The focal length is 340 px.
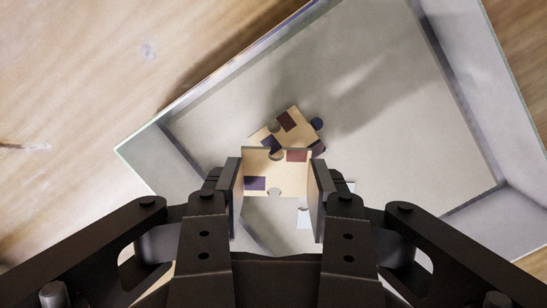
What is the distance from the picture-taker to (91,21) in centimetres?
17.5

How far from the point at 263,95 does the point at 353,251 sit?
11.8 cm

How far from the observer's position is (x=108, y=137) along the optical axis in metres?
0.197

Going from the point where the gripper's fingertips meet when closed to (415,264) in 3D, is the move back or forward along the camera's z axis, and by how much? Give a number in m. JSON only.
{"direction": "back", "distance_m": 0.041}

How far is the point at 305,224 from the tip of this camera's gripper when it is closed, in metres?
0.063

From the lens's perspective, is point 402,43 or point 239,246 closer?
point 402,43

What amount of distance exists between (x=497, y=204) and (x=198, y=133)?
17.8 cm

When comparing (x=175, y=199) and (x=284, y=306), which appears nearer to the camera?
(x=284, y=306)

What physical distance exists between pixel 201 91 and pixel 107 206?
3.83 inches

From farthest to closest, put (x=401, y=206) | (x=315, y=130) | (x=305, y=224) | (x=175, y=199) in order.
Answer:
(x=305, y=224)
(x=315, y=130)
(x=175, y=199)
(x=401, y=206)

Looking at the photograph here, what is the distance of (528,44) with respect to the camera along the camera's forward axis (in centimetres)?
17.9

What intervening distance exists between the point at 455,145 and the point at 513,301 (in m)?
0.134

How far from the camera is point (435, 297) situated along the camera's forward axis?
0.093 metres

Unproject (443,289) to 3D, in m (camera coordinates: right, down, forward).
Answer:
(0.045, 0.036, 0.090)

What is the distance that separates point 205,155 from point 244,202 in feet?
0.122

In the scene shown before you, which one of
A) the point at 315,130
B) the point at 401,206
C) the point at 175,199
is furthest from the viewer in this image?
the point at 315,130

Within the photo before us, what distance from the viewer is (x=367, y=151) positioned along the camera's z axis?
0.630 feet

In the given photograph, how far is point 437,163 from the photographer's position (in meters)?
0.195

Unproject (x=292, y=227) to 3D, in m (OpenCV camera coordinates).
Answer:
(0.012, 0.046, 0.209)

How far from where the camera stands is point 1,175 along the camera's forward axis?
8.06 inches

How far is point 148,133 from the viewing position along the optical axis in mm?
178

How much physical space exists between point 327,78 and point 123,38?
110 millimetres

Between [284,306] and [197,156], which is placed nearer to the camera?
[284,306]

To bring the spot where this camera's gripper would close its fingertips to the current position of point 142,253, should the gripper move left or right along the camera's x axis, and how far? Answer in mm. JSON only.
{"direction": "left", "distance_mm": 43}

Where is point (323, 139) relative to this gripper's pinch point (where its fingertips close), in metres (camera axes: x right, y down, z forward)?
(0.027, -0.021, 0.036)

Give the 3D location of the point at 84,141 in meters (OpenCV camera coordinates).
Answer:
(-0.111, -0.007, 0.197)

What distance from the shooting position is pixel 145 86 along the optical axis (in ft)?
0.611
